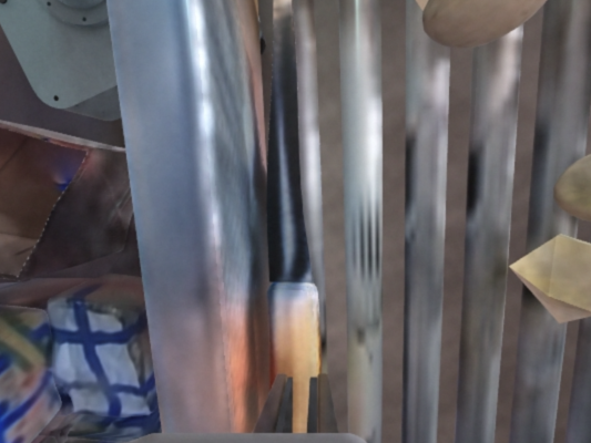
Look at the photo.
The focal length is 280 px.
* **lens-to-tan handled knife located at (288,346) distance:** 0.135 metres
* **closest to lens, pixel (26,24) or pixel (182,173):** pixel (182,173)
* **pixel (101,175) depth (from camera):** 0.851 metres
